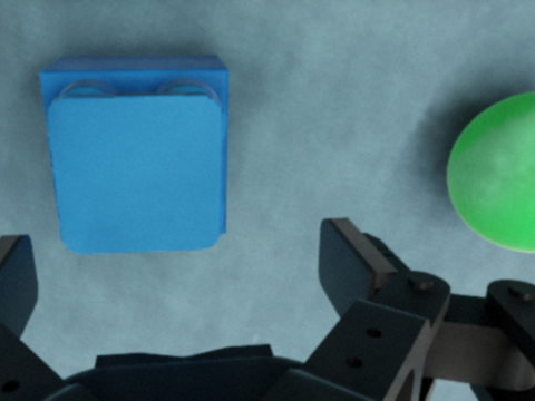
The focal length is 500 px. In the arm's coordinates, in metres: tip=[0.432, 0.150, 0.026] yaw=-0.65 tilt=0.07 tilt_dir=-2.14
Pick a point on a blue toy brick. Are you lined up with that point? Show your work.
Blue toy brick: at (113, 184)
Where the gripper would land: (177, 227)
Offset right in the image: about -0.020 m
Offset up in the image: about 0.016 m
Image right, in the arm's axes = (cos(yaw), sin(yaw)) = (cos(-0.65), sin(-0.65)) = (0.796, -0.605)
Image up, in the arm's axes = (-sin(yaw), cos(yaw)) = (0.605, 0.796)
Move = offset right * image right + offset up * image up = -0.020 * (0.796, -0.605) + 0.016 * (0.605, 0.796) = (-0.006, 0.025) m
Goal = tip + move = (0.432, 0.150) + (-0.006, 0.025) = (0.426, 0.175) m
Length of the move = sqrt((-0.006)^2 + 0.025^2) = 0.026 m
Lined up (within 0.02 m)? 0.026 >= 0.02, so no
